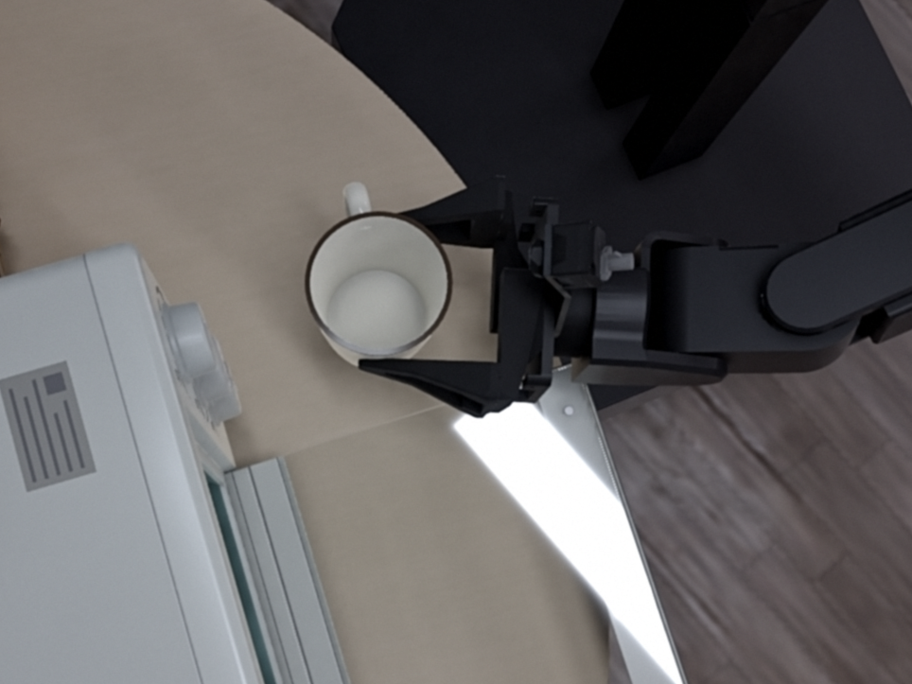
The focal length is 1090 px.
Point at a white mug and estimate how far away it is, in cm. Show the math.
Position in the image: (377, 255)
Opposite edges: (331, 346), (416, 220)
Apparent size = sqrt((416 - 331)^2 + (346 - 220)^2) = 152 px
True size: about 8.0 cm
Depth = focal length * true size / apparent size = 1090 * 8.0 / 152 = 57.4 cm
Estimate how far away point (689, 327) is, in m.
0.575
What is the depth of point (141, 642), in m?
0.433
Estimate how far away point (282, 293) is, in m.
0.739
